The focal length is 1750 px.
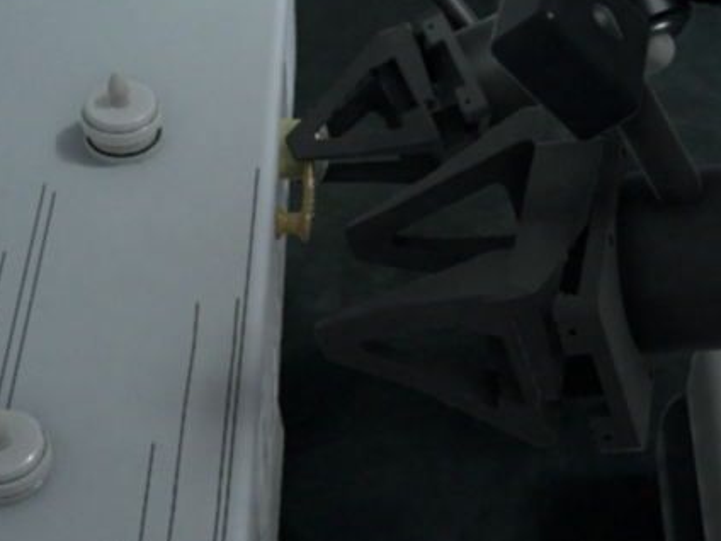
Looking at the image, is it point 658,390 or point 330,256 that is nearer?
point 658,390

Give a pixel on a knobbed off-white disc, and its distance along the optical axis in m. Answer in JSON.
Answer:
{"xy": [9, 446], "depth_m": 0.543}

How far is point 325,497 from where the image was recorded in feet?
3.68

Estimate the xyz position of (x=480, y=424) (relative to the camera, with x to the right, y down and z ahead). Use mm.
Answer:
(80, 102, 1165)

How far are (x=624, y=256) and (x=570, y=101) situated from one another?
6.0 centimetres

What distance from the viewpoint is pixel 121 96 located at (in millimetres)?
649

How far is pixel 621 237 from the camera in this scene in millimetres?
518

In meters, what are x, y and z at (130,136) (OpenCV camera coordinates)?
(-0.085, -0.049, 0.649)

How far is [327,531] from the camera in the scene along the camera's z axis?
3.618 feet

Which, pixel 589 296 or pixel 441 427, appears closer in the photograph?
pixel 589 296

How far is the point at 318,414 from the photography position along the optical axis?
1.17 metres

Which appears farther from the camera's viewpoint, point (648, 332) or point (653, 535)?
point (653, 535)

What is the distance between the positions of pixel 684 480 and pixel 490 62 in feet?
0.89

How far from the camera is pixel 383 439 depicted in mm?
1156

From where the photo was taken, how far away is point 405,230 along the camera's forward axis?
1.30 meters

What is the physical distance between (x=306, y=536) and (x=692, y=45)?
0.60m

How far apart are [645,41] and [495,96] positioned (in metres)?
0.44

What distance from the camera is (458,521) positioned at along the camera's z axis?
110.8 cm
